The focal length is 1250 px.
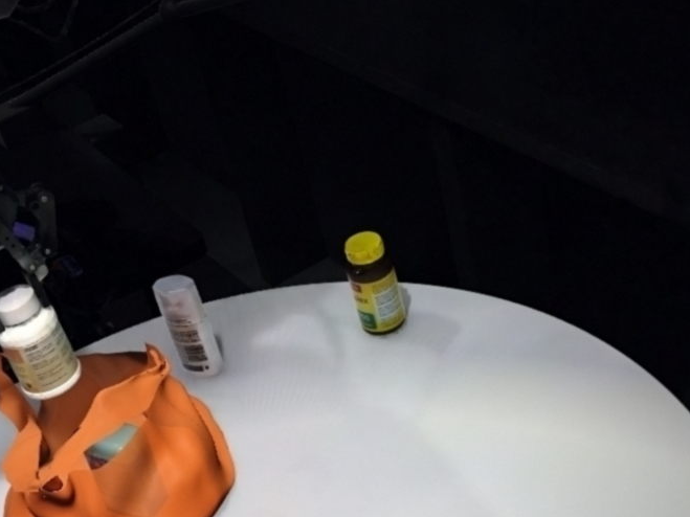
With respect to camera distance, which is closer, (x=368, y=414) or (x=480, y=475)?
(x=480, y=475)

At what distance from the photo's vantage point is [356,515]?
1137mm

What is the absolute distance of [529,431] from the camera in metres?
1.174

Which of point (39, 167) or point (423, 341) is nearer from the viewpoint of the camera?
point (423, 341)

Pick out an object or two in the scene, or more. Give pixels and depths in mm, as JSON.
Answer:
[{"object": "white cylinder container", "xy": [191, 343], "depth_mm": 1324}, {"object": "pill bottle", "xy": [25, 349], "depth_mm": 1093}, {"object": "dark bottle", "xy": [370, 299], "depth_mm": 1311}, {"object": "orange bag", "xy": [174, 435], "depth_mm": 1169}]

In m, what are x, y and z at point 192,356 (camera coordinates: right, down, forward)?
(-0.163, 0.104, 1.335)

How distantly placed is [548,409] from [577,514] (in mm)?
137

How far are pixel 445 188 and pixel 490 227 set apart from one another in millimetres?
119

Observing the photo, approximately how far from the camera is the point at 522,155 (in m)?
2.311

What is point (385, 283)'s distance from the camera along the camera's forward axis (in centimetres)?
130.4

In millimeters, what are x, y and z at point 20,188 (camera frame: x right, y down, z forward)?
(-481, -103, 1857)

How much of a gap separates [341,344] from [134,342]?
254 millimetres

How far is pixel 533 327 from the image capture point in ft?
4.255

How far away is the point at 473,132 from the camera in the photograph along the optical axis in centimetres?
222.2

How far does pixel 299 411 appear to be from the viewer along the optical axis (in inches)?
50.05

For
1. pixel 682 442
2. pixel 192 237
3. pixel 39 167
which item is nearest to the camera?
pixel 682 442

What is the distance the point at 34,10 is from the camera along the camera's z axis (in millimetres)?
1352

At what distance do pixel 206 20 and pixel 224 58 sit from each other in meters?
0.108
